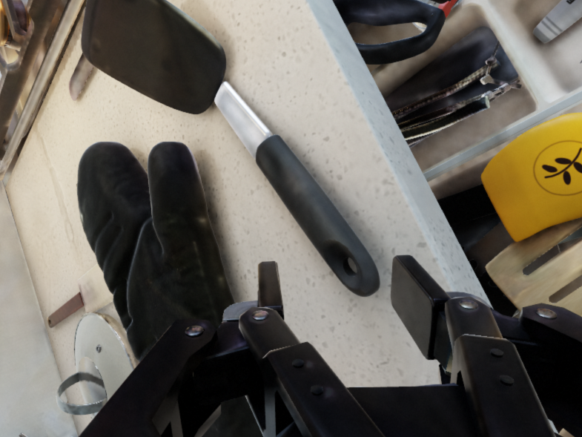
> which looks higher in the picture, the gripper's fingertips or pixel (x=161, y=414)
The gripper's fingertips.
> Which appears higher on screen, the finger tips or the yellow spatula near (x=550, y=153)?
The yellow spatula near (x=550, y=153).
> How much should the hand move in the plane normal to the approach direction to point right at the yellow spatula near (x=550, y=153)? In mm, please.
Right: 156 millimeters / up: 32 millimeters.
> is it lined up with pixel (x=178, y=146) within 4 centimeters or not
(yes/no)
No.
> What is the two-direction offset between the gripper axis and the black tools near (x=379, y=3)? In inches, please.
Right: 2.7 inches / up: 5.2 inches.
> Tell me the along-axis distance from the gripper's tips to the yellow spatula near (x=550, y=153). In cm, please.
10.7 centimeters.
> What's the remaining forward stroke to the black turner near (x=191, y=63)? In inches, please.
7.1 inches.
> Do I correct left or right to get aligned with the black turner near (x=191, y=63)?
Left.
